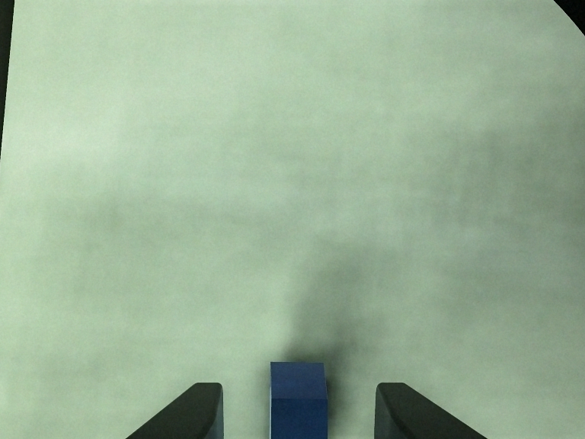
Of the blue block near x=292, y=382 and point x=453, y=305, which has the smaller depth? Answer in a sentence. Between the blue block near x=292, y=382 and point x=453, y=305, the one more in the foreground is the blue block near x=292, y=382.
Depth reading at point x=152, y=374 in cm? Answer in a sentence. The range from the camera to point x=152, y=374 is 15 cm.
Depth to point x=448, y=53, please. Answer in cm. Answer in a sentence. Point x=448, y=53 lies at roughly 16 cm from the camera.
